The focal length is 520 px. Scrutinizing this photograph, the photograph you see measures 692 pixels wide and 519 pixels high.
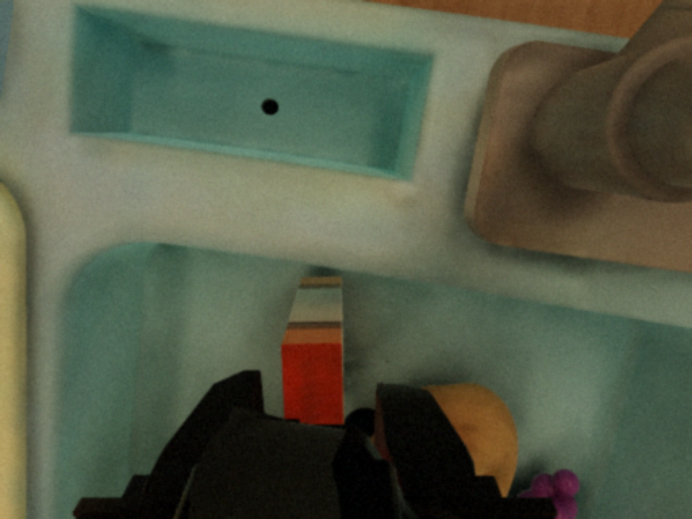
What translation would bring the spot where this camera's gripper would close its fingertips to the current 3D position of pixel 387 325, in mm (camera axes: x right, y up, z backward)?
(24, 16, -62)

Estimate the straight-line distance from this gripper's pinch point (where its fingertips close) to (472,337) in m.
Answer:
0.087

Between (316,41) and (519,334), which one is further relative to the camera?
(519,334)

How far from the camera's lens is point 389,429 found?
119 millimetres

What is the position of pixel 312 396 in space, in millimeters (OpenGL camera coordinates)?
(-9, -36, -137)

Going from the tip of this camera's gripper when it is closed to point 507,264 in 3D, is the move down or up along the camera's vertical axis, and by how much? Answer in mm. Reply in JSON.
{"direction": "up", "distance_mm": 41}

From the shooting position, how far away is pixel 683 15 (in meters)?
0.096

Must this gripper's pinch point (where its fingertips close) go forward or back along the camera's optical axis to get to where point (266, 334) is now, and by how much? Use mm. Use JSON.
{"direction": "forward", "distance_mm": 62}

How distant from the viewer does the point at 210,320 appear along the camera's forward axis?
20.8 centimetres

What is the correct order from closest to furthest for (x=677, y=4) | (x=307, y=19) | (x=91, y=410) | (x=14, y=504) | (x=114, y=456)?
(x=677, y=4) → (x=307, y=19) → (x=14, y=504) → (x=91, y=410) → (x=114, y=456)

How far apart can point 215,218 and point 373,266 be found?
0.149ft

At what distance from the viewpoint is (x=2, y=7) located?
127mm

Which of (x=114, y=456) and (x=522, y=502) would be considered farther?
(x=114, y=456)

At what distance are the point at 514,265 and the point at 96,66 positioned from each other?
12.9cm

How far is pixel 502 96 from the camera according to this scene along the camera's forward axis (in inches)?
4.99

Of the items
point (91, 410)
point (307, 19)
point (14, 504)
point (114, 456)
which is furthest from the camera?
point (114, 456)

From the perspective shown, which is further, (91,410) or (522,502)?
(91,410)

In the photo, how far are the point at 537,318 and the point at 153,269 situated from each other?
154 millimetres

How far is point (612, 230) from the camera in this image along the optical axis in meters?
0.134

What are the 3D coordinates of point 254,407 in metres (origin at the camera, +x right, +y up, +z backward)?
(-0.024, -0.039, -0.135)

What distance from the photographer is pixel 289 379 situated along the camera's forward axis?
13.6cm

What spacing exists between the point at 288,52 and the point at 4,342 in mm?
113

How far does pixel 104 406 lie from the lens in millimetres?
187

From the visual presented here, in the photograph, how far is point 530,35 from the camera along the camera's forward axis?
132 mm

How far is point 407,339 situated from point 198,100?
11.9 centimetres

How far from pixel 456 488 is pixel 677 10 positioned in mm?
100

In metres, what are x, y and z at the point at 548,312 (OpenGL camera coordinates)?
(0.081, -0.021, -0.208)
